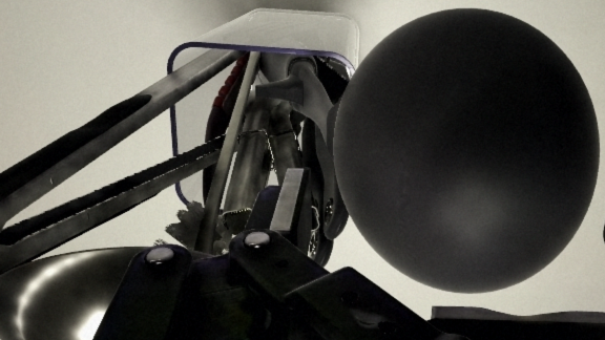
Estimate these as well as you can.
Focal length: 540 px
Operator: I'm wondering whether the black ladle at 450,132 is less wide than 200 mm.
(A) No (B) Yes
Robot: (B)
